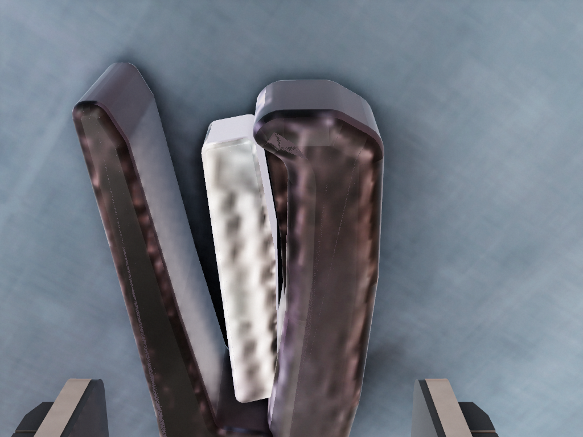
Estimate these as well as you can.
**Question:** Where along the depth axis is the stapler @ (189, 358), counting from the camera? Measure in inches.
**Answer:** 5.6 in.

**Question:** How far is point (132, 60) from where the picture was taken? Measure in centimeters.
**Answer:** Somewhere near 14.5 cm.

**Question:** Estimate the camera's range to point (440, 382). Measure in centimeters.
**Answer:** Point (440, 382) sits about 15.0 cm away.

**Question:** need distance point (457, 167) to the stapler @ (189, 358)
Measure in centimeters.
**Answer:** roughly 7.3 cm

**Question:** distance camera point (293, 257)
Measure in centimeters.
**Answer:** 13.5 cm or so.

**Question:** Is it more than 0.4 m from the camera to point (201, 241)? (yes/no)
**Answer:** no

